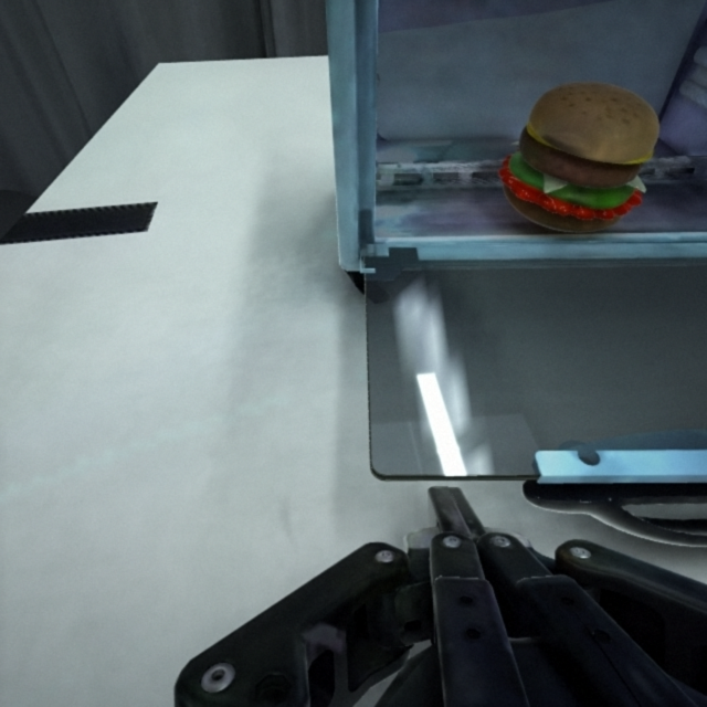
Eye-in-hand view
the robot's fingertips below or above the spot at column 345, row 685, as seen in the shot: Above
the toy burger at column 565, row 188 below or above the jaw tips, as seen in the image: Above
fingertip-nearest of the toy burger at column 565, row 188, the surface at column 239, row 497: The surface at column 239, row 497
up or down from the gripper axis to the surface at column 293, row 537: Down
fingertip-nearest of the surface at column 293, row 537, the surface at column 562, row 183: The surface at column 293, row 537
